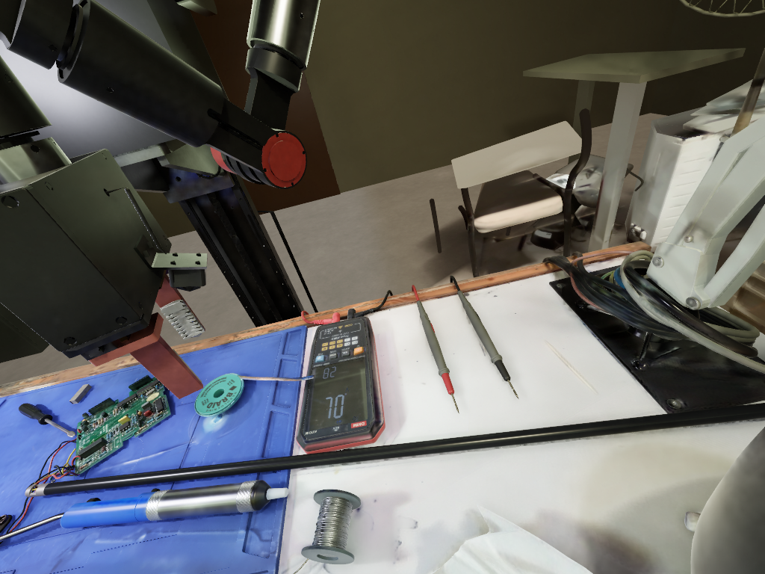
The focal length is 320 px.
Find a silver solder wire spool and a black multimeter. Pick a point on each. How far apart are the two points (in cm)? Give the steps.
Silver solder wire spool: pixel (327, 528), depth ~ 19.5 cm
Black multimeter: pixel (327, 412), depth ~ 27.4 cm
Gap in the image plane ~ 4.2 cm
Depth gap = 27.4 - 19.5 = 7.9 cm
Distance = sqrt(gap in the image plane**2 + depth gap**2) = sqrt(4.2**2 + 7.9**2) = 8.9 cm
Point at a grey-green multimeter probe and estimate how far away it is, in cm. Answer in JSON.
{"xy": [474, 317], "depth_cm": 33.5}
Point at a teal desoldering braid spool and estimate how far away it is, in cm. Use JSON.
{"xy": [213, 392], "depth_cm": 32.5}
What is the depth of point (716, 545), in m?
0.117
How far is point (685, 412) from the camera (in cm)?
22.0
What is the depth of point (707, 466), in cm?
20.2
